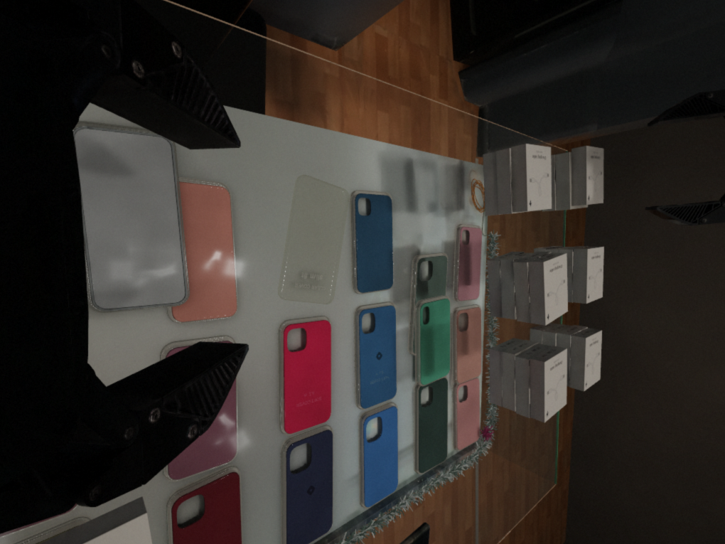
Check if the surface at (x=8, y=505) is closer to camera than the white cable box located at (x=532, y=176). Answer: yes
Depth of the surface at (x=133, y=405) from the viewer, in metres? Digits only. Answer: 0.111
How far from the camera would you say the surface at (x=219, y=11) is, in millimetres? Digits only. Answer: 630
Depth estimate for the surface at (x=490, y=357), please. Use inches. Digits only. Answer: 19.5
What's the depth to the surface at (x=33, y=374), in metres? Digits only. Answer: 0.064
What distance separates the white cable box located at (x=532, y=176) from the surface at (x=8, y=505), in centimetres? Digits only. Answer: 48.7
